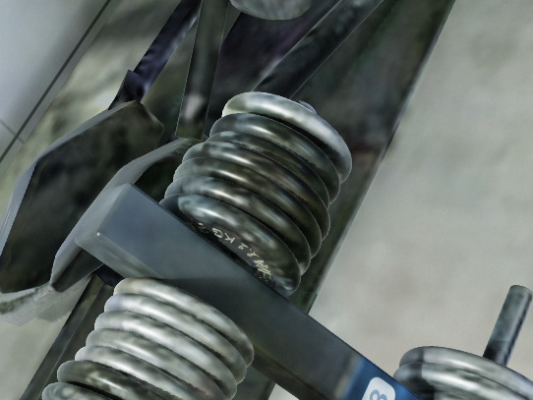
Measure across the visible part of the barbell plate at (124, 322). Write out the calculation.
Physical span: about 11.6 cm
Edge pixels: (103, 312), (236, 385)
Span in the image = sqrt((236 - 103)^2 + (385 - 312)^2) = 152 px
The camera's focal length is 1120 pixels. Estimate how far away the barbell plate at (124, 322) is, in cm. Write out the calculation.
Distance = focal length * physical span / span in the image = 1120 * 11.6 / 152 = 85.5 cm
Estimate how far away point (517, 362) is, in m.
1.95
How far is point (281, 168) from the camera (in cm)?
88.1
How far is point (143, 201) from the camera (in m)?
0.85
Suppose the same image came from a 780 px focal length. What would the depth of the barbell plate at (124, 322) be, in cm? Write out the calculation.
Distance = focal length * physical span / span in the image = 780 * 11.6 / 152 = 59.5 cm
